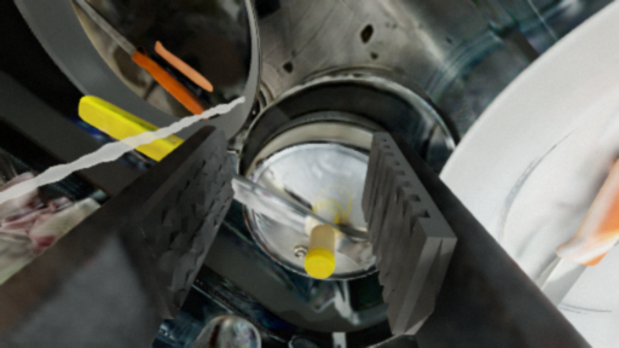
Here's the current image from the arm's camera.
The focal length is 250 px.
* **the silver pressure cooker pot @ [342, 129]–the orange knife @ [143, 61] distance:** 240 mm
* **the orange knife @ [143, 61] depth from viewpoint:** 280 mm
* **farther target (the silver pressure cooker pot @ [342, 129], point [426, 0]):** point [426, 0]
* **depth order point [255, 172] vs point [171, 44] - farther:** point [171, 44]
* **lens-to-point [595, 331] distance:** 163 mm
